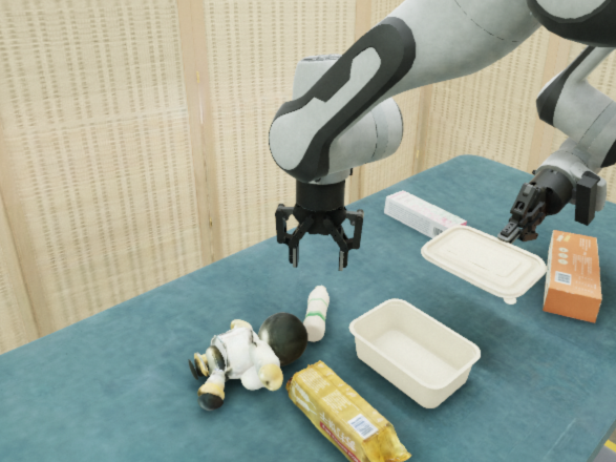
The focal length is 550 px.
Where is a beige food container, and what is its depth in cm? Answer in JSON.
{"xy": [405, 351], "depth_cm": 88.7}
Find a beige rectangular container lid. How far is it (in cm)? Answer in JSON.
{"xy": [466, 259], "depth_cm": 90.1}
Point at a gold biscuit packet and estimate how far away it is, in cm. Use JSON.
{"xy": [319, 399], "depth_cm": 72.9}
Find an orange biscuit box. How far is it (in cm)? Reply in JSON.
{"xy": [573, 284], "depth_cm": 99.2}
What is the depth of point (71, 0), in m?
1.270
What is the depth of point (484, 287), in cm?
84.8
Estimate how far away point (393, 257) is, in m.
1.139
